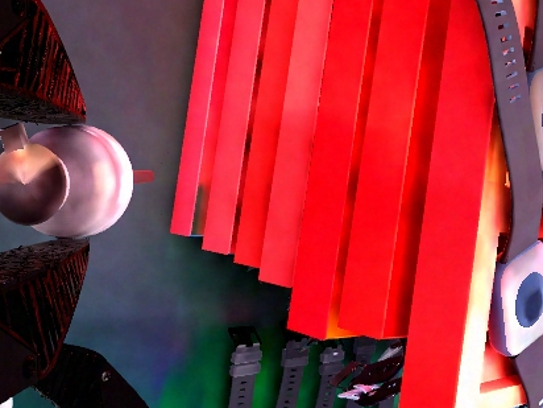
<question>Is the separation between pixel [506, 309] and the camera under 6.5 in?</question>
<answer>No</answer>
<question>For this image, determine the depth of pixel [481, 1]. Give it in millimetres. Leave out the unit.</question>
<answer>218</answer>
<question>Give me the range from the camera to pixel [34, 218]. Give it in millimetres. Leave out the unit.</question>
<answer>174</answer>
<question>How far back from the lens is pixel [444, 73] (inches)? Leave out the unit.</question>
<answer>9.9</answer>
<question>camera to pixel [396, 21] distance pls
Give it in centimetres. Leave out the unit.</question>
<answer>27.7</answer>
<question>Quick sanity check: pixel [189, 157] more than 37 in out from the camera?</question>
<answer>No</answer>
